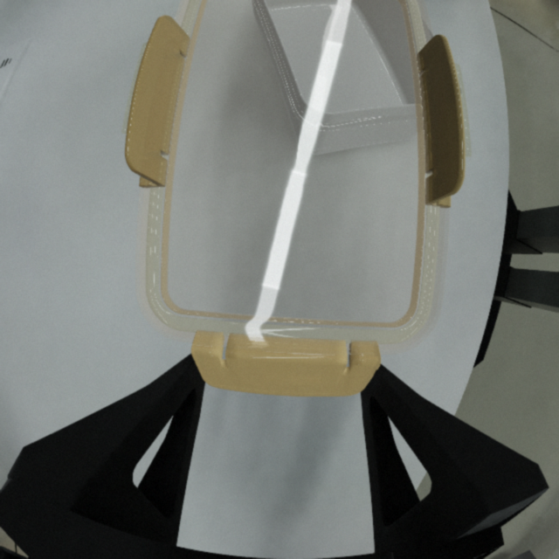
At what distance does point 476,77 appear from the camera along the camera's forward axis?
0.628ft

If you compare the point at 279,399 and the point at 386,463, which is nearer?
the point at 386,463

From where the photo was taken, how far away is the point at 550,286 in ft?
0.862

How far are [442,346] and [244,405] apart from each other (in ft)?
0.556

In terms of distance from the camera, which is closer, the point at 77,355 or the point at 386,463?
the point at 386,463

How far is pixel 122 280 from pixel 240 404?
13.6 cm

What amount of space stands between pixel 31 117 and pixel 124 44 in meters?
0.127

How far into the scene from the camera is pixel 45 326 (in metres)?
0.212

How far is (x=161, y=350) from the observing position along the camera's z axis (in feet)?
0.698

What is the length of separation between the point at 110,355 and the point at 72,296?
62 millimetres

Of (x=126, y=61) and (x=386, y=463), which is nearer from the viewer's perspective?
(x=386, y=463)

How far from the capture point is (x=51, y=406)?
0.219 meters

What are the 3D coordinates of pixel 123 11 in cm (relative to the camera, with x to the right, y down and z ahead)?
(-16.8, -28.8, 18.5)

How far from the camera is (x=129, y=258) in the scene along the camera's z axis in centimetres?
20.7

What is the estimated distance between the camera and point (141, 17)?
187 mm

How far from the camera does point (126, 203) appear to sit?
0.203 m

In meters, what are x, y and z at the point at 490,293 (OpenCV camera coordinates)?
(0.185, 0.013, 0.209)
